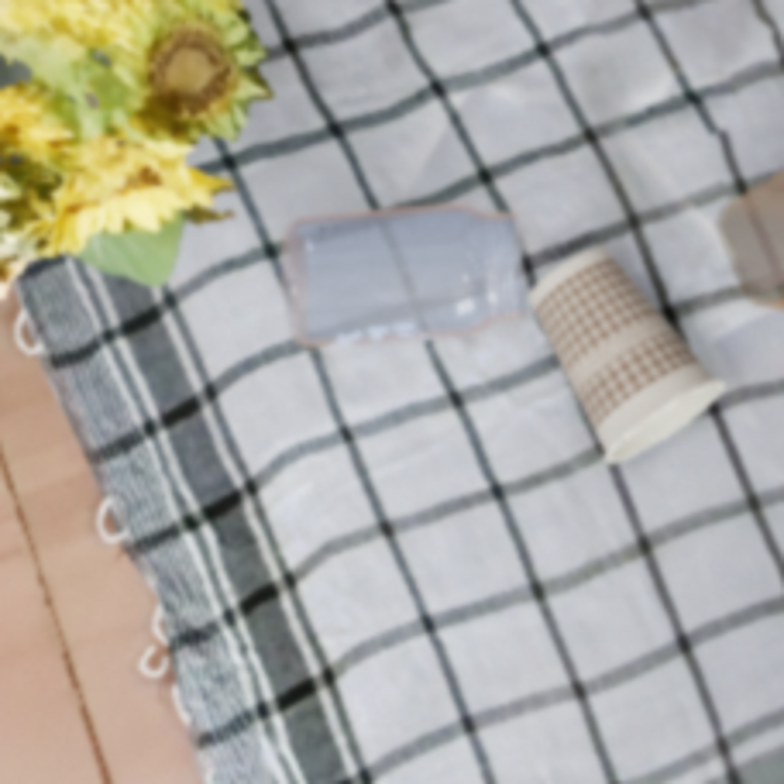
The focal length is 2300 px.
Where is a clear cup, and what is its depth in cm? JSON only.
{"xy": [369, 252], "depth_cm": 119.2}
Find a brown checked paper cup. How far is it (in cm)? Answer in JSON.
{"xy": [655, 369], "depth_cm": 117.0}
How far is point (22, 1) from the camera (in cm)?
103.9
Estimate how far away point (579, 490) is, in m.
1.227
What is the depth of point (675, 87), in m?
1.261
